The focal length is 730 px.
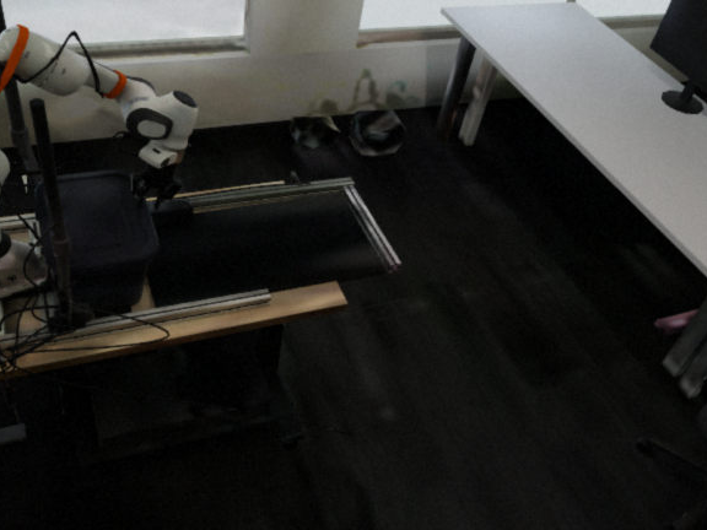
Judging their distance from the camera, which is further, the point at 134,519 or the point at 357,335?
the point at 357,335

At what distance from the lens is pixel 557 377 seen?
122.45 inches

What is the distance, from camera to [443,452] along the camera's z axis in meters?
2.747

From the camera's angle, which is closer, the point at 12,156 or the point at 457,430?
the point at 457,430

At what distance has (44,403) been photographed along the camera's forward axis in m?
2.620

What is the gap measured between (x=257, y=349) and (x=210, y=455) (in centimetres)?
42.5

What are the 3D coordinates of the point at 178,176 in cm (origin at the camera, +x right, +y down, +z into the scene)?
(-89.2, -45.3, 367.8)

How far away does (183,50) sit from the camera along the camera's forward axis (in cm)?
371.3

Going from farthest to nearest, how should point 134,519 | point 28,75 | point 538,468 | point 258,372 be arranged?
point 538,468, point 258,372, point 134,519, point 28,75

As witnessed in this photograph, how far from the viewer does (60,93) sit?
5.421 feet

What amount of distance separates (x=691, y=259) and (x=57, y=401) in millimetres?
2371

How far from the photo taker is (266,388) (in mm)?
2553

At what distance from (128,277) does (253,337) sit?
3.067 ft

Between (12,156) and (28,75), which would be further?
(12,156)

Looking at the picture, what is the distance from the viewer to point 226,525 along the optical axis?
7.880 ft

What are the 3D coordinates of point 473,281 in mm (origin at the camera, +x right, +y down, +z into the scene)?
(568, 79, 3460)

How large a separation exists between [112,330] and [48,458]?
0.799 metres

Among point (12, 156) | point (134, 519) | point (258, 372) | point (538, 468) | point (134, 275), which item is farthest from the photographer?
point (12, 156)

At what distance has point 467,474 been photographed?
2694 millimetres

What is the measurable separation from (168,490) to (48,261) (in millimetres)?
1015

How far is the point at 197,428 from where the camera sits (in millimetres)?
2466

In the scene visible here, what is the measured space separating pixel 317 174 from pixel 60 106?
1.335 meters

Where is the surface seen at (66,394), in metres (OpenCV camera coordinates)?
(-0.953, 0.430, 2.391)
